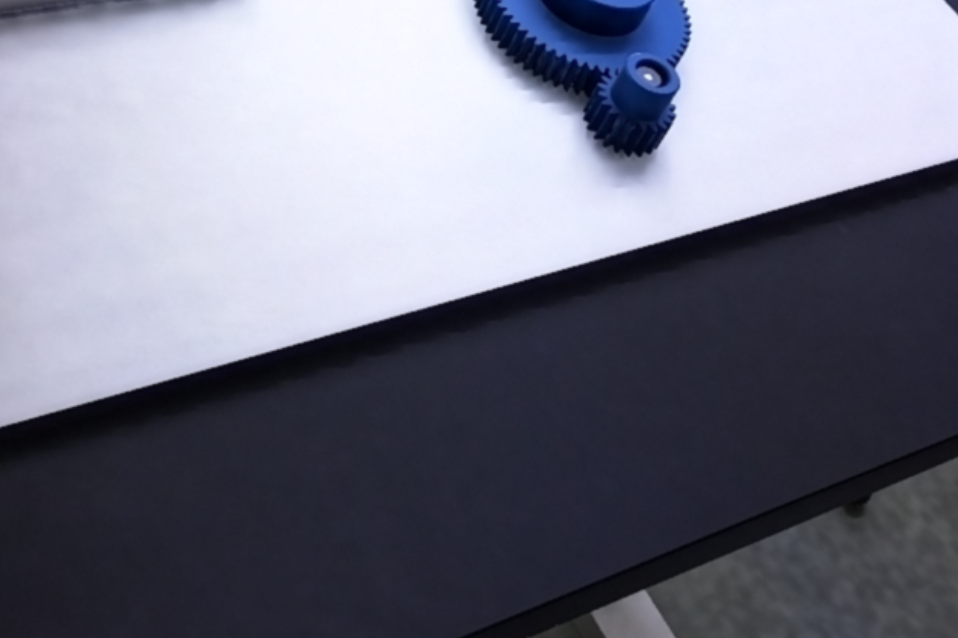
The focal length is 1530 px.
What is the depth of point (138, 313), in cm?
33.1
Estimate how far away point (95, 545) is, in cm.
30.2
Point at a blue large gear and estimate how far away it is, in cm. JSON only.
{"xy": [577, 35], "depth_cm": 41.7}
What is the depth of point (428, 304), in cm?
35.6
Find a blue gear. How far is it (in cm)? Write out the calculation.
Position in the image: (639, 112)
Endpoints: (610, 144), (662, 59)
Size in pixels = √((662 - 610)² + (144 - 59)²) = 100 px
Real size ≈ 2.6 cm
Depth = focal length × real size / size in pixels = 1530 × 2.6 / 100 = 39.8 cm
